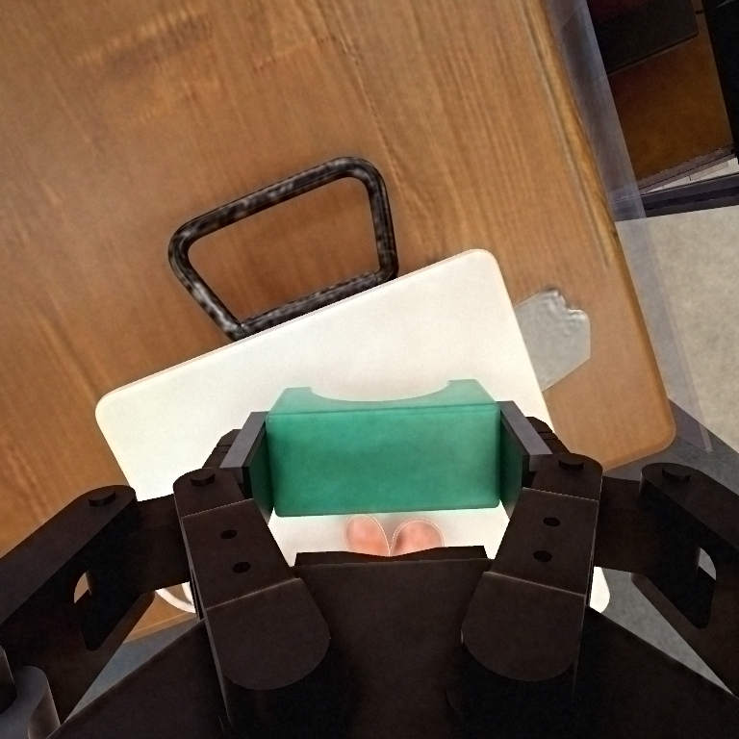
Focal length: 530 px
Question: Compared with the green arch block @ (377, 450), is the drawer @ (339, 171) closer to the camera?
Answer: No.

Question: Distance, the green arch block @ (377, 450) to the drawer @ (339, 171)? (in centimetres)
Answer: 14.1

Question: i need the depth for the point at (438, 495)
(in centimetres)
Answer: 13.9

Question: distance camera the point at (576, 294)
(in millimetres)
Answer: 278

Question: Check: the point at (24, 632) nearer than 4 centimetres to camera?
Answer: No.

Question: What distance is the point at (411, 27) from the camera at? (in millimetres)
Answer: 252

